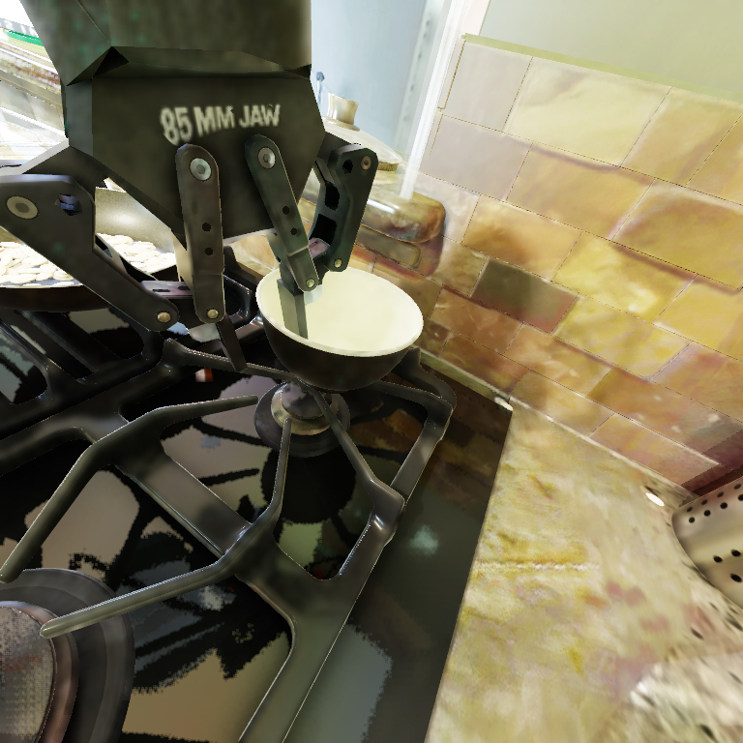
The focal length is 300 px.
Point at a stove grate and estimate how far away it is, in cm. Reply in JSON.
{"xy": [277, 580], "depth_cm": 16.0}
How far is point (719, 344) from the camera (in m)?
0.26
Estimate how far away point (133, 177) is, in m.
0.10
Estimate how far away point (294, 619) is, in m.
0.15
